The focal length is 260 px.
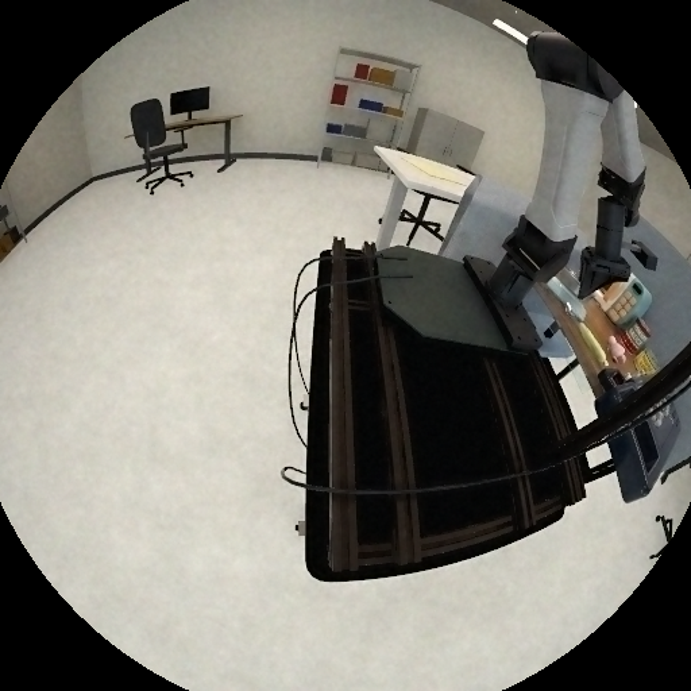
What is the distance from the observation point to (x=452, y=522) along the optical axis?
216 millimetres

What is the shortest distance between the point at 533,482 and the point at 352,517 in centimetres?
25.9

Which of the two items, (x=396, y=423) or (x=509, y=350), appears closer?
(x=396, y=423)

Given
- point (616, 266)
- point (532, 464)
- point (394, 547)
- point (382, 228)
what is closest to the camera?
point (394, 547)

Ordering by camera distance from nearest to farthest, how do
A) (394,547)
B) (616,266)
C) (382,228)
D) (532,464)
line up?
(394,547) → (532,464) → (616,266) → (382,228)

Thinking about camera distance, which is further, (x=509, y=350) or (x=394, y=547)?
(x=509, y=350)

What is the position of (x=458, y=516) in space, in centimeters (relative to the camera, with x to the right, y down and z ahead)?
(12.1, 18.3, 22.1)

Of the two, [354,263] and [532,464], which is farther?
[354,263]

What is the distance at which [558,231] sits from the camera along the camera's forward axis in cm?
22.3

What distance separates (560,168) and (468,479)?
0.369 m

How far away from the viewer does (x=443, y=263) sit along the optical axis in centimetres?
40.3

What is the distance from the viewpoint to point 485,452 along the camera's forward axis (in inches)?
10.72

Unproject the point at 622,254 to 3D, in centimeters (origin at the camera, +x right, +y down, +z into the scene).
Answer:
(84.2, -27.6, 43.2)

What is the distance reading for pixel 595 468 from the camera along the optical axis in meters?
0.494

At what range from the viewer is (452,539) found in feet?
0.634

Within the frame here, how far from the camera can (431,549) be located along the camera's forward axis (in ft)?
0.593

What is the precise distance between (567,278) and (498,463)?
1.321ft

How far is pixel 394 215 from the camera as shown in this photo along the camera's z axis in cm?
117.3

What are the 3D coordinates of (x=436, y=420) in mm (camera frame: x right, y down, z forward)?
(109, 90, 291)

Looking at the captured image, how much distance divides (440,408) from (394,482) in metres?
0.132

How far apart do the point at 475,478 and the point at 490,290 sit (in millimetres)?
261

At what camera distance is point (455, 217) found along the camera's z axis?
0.611 m

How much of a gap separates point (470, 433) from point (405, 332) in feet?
0.550
